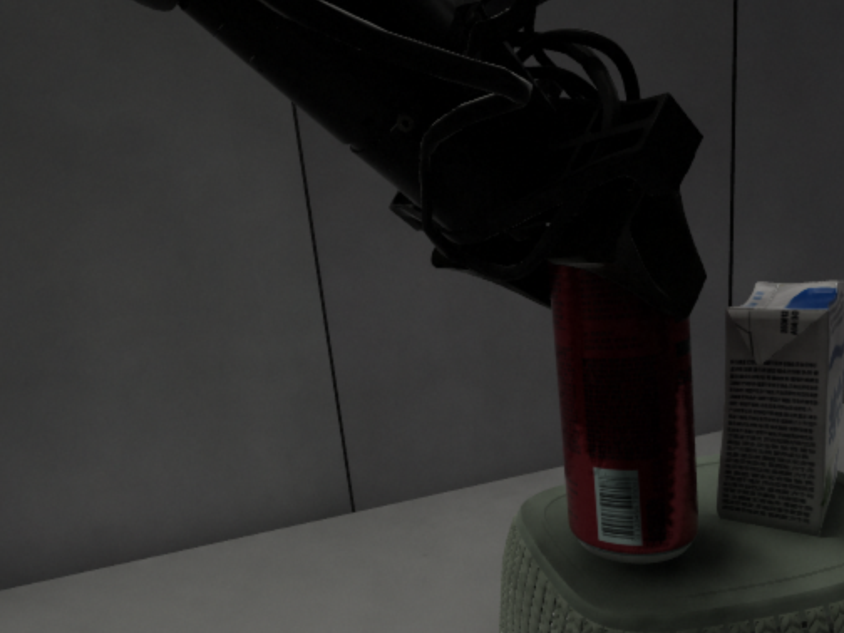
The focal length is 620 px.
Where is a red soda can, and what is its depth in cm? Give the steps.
Location: (623, 337)
Edges: (559, 415), (693, 405)
Span in the image = sqrt((693 - 559)^2 + (415 - 405)^2) = 134 px
True span: about 5.5 cm
Depth = focal length * true span / span in the image = 620 * 5.5 / 134 = 25.4 cm
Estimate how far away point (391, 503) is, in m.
0.591
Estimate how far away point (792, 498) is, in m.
0.283
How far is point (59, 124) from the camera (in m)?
0.466
